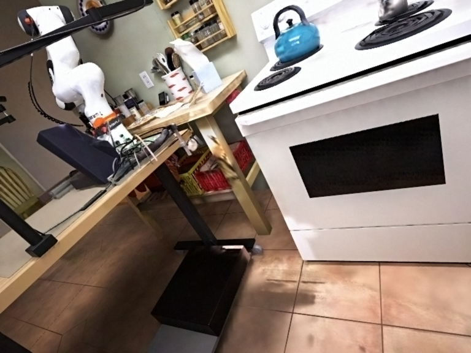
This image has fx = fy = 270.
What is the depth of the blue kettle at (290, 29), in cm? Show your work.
Real size ≈ 20.7 cm
Opposite edges: (280, 9), (303, 55)
Size in pixels = √((303 - 280)² + (55 - 9)²) = 51 px
Depth = focal length · real size / size in pixels = 270 · 20.7 / 51 = 109.6 cm
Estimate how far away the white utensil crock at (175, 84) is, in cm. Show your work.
Real size ≈ 13.1 cm
Opposite edges: (169, 89), (186, 79)
Size in pixels = √((186 - 169)² + (89 - 79)²) = 20 px
Depth = focal length · real size / size in pixels = 270 · 13.1 / 20 = 176.8 cm
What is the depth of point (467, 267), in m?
1.054
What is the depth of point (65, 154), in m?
1.044
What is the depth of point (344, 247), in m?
1.217
